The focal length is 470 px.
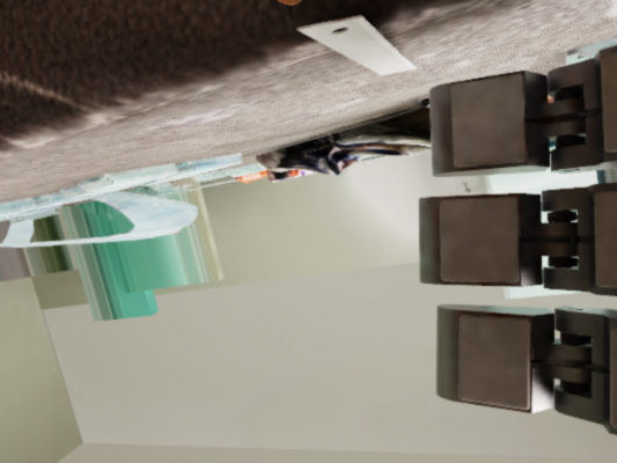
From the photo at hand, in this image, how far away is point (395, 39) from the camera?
0.156 meters

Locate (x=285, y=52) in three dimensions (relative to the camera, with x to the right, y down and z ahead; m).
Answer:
(-0.007, -0.058, 0.151)

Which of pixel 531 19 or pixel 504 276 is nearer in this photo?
pixel 504 276

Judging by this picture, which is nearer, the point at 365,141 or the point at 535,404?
the point at 535,404

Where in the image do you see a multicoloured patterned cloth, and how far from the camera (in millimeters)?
(409,140), 459 millimeters

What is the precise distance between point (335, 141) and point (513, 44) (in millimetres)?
325

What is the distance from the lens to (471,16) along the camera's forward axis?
147 mm

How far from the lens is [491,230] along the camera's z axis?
0.143m

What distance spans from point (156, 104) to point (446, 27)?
0.107m

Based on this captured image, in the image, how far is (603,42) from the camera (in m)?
0.264

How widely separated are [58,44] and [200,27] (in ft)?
0.209

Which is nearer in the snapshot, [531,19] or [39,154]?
[531,19]

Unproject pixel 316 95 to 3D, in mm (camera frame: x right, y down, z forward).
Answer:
(4, -69, 238)

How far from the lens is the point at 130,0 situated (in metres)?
0.164

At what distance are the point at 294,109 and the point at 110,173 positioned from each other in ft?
0.755

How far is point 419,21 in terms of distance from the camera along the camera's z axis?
0.140m

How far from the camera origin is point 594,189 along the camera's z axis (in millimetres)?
131

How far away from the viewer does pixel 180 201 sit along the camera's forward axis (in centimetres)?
64.3
